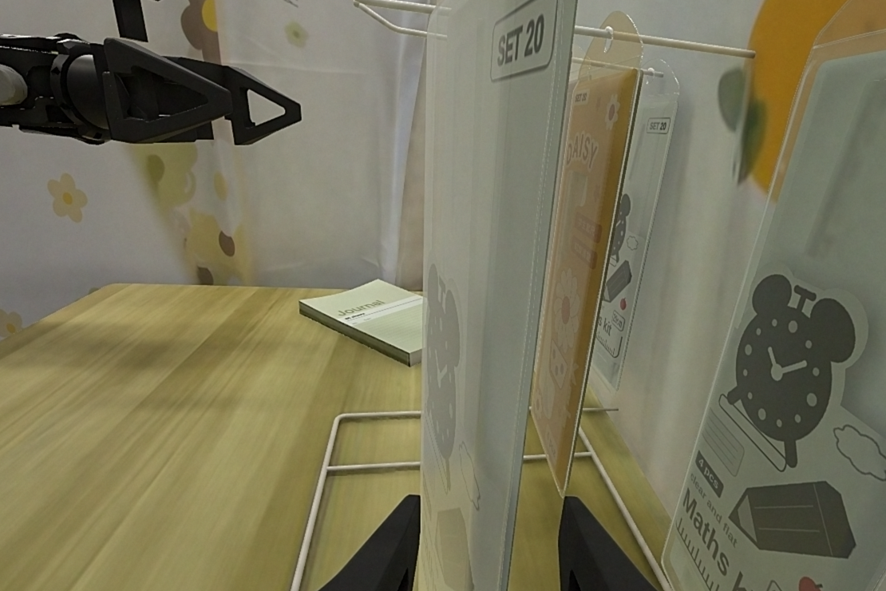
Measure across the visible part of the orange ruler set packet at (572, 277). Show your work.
Actual span ≈ 23.3 cm
Edge pixels: (542, 446), (621, 10)
Span in pixels = sqrt((621 - 542)^2 + (446 - 10)^2) = 443 px
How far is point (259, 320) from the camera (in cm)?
56.4
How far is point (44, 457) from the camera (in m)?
0.33
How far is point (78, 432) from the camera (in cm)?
35.3
